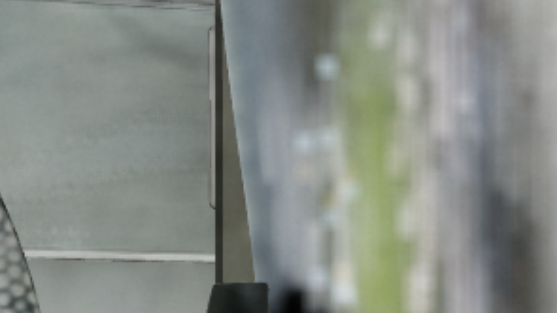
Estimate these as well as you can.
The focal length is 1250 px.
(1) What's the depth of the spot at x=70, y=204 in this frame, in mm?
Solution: around 504 mm
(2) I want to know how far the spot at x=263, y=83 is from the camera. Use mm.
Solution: around 159 mm
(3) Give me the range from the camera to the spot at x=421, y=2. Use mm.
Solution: around 143 mm
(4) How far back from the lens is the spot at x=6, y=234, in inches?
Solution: around 14.8 in
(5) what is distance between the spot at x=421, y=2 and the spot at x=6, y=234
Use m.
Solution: around 0.256 m
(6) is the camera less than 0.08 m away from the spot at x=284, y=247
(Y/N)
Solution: N
